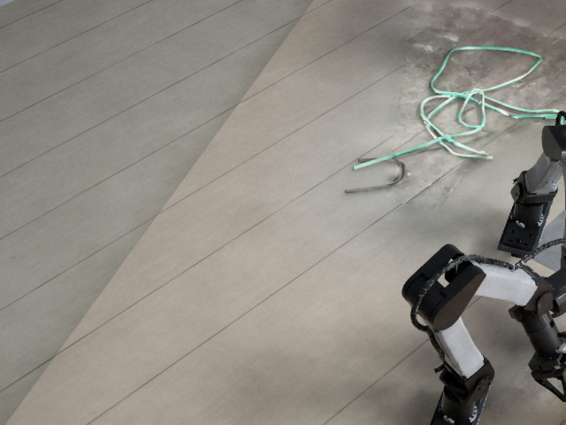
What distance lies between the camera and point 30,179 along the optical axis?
308.6 cm

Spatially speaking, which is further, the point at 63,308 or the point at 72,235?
the point at 72,235

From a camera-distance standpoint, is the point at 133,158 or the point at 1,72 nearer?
the point at 133,158

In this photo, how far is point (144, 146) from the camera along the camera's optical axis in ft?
10.475

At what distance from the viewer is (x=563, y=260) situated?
8.009 feet

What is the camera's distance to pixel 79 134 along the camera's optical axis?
3236 millimetres

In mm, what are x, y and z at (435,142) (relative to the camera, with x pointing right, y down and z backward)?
(398, -183, -3183)

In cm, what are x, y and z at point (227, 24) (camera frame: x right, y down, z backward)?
(-16.6, -56.5, -366.9)

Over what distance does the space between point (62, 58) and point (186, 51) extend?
35.7cm

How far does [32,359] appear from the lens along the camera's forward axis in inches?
102.55

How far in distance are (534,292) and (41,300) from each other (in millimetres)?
1137

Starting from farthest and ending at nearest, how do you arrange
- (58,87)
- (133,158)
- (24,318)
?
(58,87) > (133,158) > (24,318)

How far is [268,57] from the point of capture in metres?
3.524

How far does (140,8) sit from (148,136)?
0.674 meters

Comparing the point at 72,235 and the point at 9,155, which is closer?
the point at 72,235

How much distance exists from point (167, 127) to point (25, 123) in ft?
1.261

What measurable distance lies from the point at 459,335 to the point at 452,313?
10.6 centimetres

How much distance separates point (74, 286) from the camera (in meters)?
2.780

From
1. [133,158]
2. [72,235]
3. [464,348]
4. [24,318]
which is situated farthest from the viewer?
[133,158]

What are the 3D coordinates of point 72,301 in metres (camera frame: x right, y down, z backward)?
(-0.474, 0.200, -2.741)

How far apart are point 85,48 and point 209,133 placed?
57.1 cm

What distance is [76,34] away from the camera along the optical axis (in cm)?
362.7

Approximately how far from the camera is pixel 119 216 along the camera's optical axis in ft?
9.750
